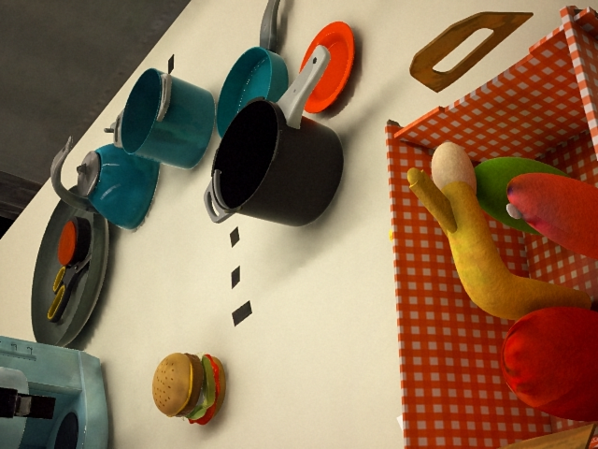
Which one is closer up, the teal kettle at (119,179) or the toy hamburger at (182,385)?
The toy hamburger
What's the z-distance of the red fruit at (535,200) from the camera?
0.547 m
Report the depth difference of the spot at (136,13) with respect to the black pot at (277,165).
0.892 m
Please tell me the depth of the teal pot at (151,109) as seen from the camera.
1.240 m
Relative to the camera, is the spot at (276,358) nearer than the spot at (74,23)?
Yes
What's the depth of the spot at (42,222) in this frame?
1.686 m
Work out how much farther the spot at (351,394) lies from the camera than the spot at (544,431) does.
0.198 m
From the camera, how far is the spot at (387,429)?
0.766 m
